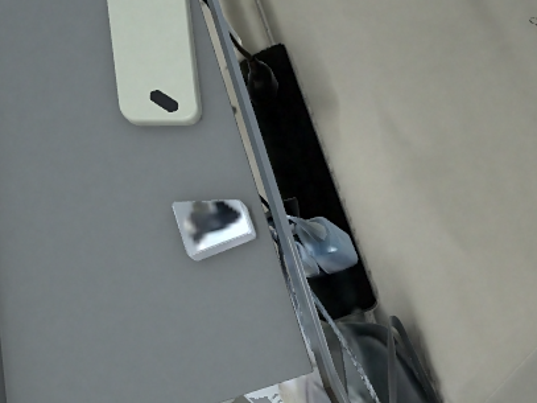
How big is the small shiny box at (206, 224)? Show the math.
Real size ≈ 4.8 cm
Endpoints: (180, 233), (247, 211)
Size in the image = √((247 − 180)² + (233 − 211)²) = 71 px
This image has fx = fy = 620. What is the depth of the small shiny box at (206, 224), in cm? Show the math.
Distance = focal length × real size / size in the image = 620 × 4.8 / 71 = 41.9 cm
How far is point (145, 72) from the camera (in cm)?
47.7
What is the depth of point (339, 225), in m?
0.55
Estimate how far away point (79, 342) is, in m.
0.43
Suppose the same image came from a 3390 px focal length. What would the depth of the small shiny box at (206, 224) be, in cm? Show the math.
Distance = focal length × real size / size in the image = 3390 × 4.8 / 71 = 229.2 cm
